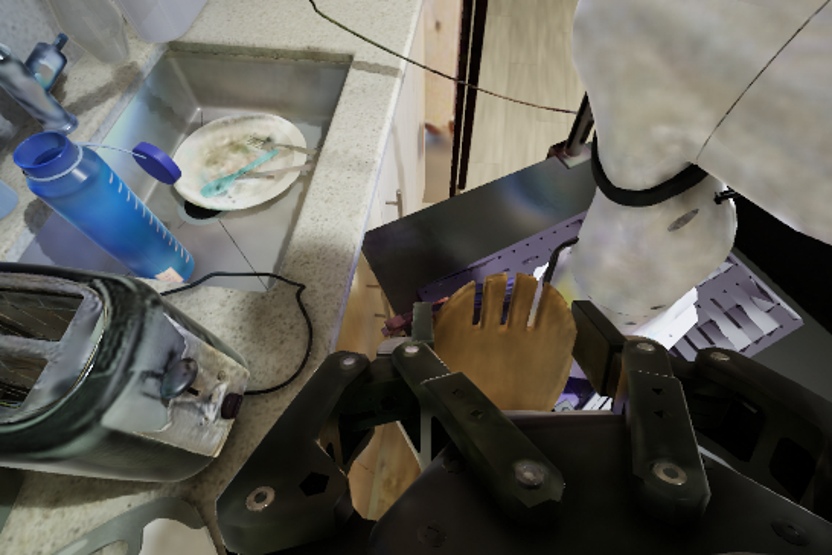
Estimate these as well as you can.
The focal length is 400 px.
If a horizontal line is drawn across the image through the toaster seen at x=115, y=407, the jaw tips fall above it.
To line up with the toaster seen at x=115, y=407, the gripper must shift left.
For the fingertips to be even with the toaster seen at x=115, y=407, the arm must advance 70mm.
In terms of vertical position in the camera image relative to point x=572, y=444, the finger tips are further up.
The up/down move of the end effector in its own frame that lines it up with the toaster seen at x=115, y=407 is 104mm down.
